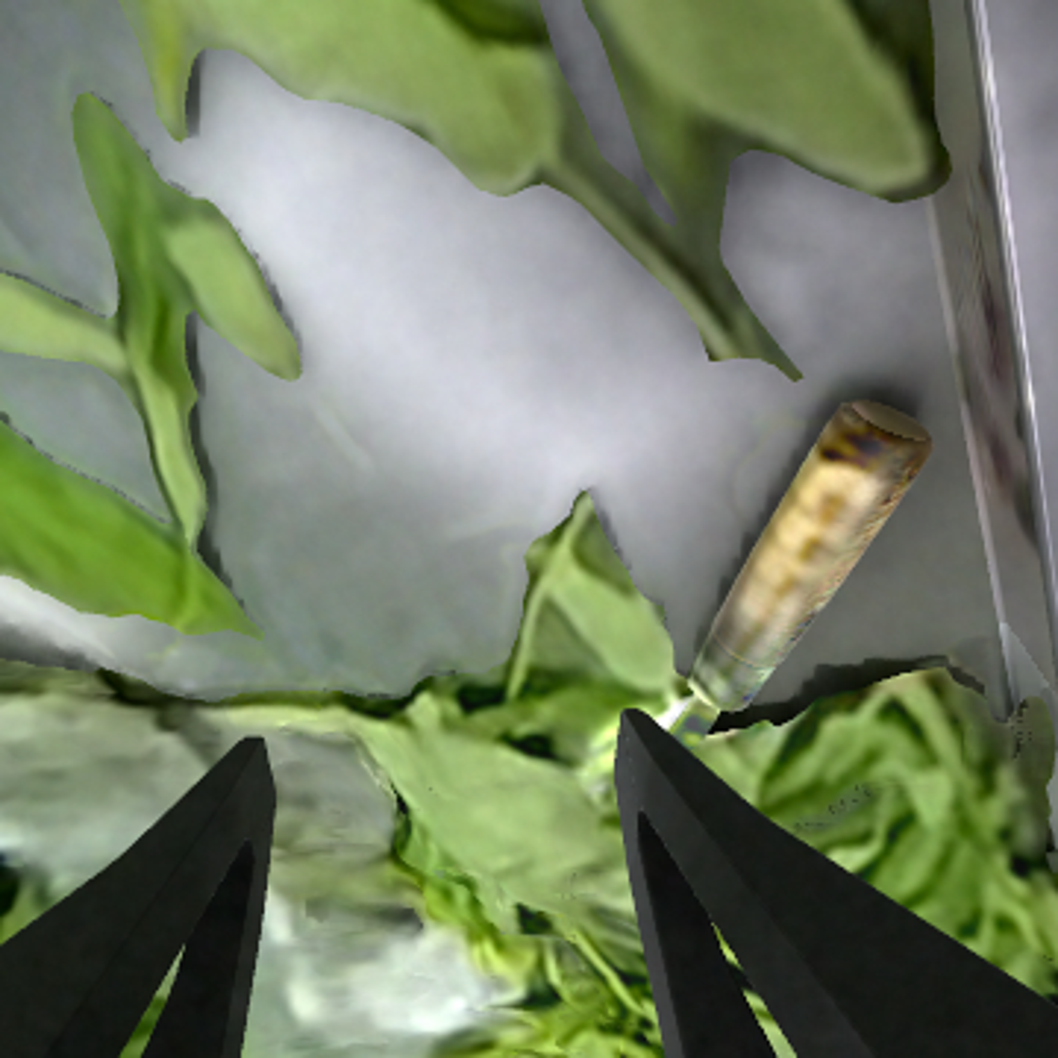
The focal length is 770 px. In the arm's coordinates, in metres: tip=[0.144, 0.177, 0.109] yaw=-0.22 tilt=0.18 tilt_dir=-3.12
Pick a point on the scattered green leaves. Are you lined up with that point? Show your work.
Scattered green leaves: at (321, 4)
Going straight down, the gripper lands at: (516, 410)
Gap right in the picture ~ -0.044 m
Gap up in the picture ~ 0.094 m
Picture right, in the arm's axes = (cos(yaw), sin(yaw)) = (cos(-0.22), sin(-0.22)) = (0.976, -0.218)
Picture up, in the arm's axes = (-sin(yaw), cos(yaw)) = (0.218, 0.976)
Move = gap right * picture right + gap up * picture up = -0.044 * (0.976, -0.218) + 0.094 * (0.218, 0.976) = (-0.022, 0.101) m
Goal = tip + move = (0.144, 0.177) + (-0.022, 0.101) = (0.122, 0.278) m
Distance to move = sqrt((-0.022)**2 + 0.101**2) = 0.103 m
Lined up (within 0.02 m)? 0.103 >= 0.02, so no
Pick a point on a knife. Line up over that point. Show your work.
Knife: at (739, 659)
Going straight down, the gripper lands at: (516, 410)
Gap right in the picture ~ 0.073 m
Gap up in the picture ~ -0.069 m
Picture right, in the arm's axes = (cos(yaw), sin(yaw)) = (cos(-0.22), sin(-0.22)) = (0.976, -0.218)
Picture up, in the arm's axes = (-sin(yaw), cos(yaw)) = (0.218, 0.976)
Move = gap right * picture right + gap up * picture up = 0.073 * (0.976, -0.218) + (-0.069) * (0.218, 0.976) = (0.056, -0.083) m
Goal = tip + move = (0.144, 0.177) + (0.056, -0.083) = (0.200, 0.094) m
Distance to move = sqrt(0.056**2 + (-0.083)**2) = 0.100 m
Lined up to begin with (within 0.02 m)? 0.100 >= 0.02, so no
